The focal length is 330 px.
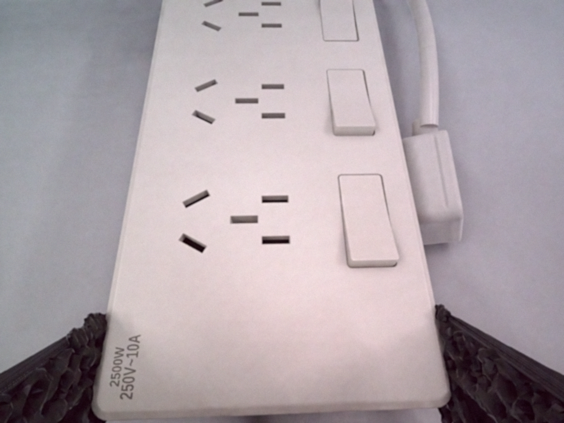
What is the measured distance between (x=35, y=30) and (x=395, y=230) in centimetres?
22.7

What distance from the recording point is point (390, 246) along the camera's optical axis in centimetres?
9.0

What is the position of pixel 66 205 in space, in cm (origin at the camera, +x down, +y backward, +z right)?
(-0.2, -14.9, -9.7)

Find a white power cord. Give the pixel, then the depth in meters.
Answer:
(431,90), 0.134 meters

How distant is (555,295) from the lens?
0.136 metres

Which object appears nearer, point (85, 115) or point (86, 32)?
point (85, 115)

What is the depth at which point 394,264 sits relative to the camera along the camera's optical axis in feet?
0.296

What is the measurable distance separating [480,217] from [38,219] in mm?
197

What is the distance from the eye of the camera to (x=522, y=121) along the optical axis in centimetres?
16.8

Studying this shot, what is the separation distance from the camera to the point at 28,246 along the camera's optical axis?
0.465 ft

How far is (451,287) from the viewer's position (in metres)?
0.137

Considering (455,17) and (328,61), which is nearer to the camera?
(328,61)

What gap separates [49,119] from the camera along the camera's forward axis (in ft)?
0.546

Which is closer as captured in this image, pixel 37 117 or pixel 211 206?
pixel 211 206

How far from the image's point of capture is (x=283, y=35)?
12.6 centimetres

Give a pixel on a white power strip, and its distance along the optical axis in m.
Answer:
[249,158], 0.103 m

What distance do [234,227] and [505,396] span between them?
70 millimetres

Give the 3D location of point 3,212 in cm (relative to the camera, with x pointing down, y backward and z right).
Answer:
(0.0, -14.8, -12.4)

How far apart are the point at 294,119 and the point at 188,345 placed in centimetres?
7.5
